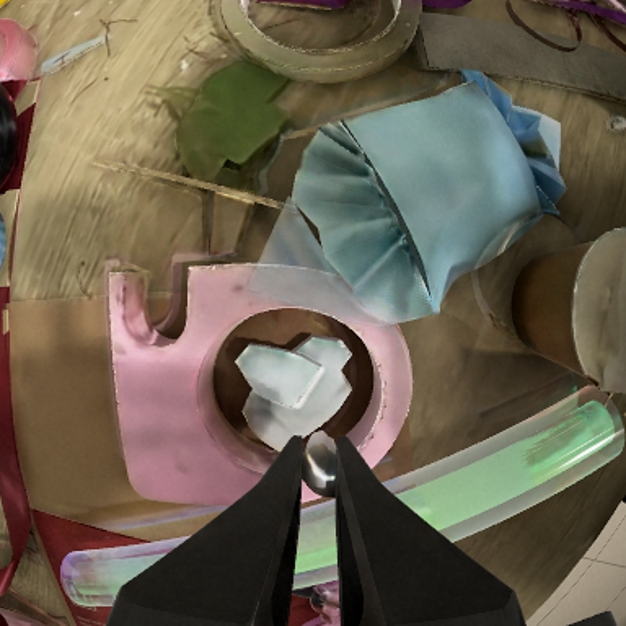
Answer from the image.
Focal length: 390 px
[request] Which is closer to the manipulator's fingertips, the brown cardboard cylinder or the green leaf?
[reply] the brown cardboard cylinder
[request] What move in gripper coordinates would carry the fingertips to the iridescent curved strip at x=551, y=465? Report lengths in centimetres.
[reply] right: 9.6 centimeters; down: 2.2 centimeters; forward: 0.8 centimeters
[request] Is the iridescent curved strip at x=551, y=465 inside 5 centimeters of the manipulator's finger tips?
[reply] no
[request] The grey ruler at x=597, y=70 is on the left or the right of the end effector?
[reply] right
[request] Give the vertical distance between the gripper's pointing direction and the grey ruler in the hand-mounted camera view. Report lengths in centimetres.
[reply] up: 15.4 centimeters
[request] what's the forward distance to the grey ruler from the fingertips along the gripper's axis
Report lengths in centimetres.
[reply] 10.5 centimeters
